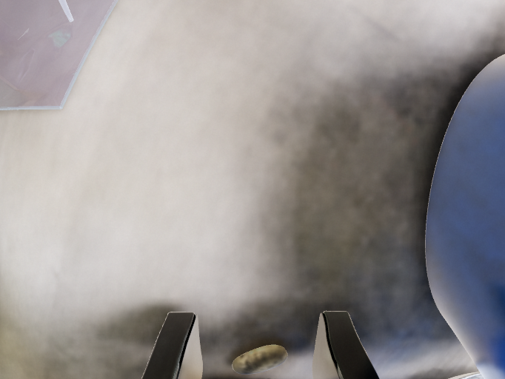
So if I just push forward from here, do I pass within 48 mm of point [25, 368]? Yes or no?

no

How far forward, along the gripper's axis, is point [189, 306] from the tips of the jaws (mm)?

6

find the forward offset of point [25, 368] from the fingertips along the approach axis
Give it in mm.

7

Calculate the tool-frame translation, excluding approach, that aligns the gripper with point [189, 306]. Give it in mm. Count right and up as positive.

[-19, 7]

